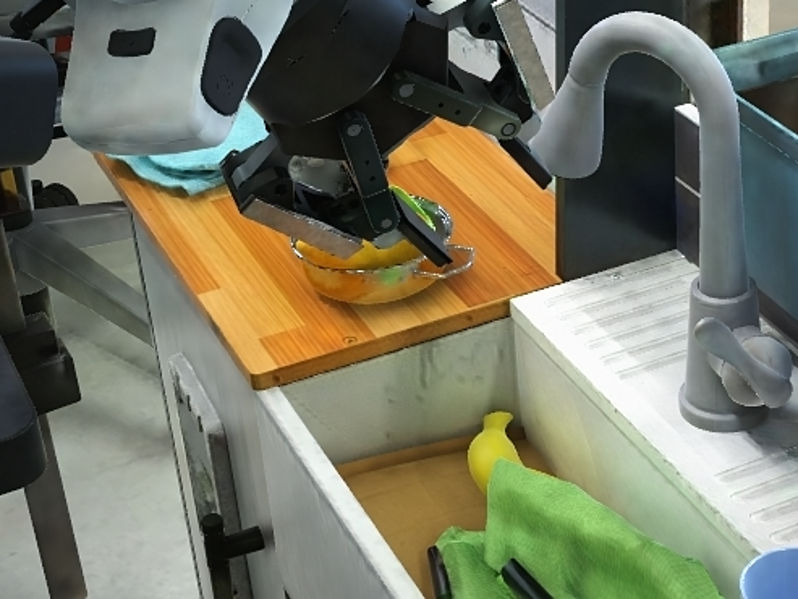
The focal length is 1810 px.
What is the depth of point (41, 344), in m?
0.869
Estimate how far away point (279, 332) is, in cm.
106.5
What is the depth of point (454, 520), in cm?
103.9
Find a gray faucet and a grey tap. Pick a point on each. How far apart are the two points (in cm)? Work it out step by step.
Gray faucet: pixel (581, 128), depth ≈ 93.6 cm
Grey tap: pixel (766, 368), depth ≈ 89.7 cm
Gap across the image ≈ 15.1 cm
Depth gap = 93.6 − 89.7 = 3.9 cm
Distance = √(gap across the image² + depth gap²) = √(15.1² + 3.9²) = 15.6 cm
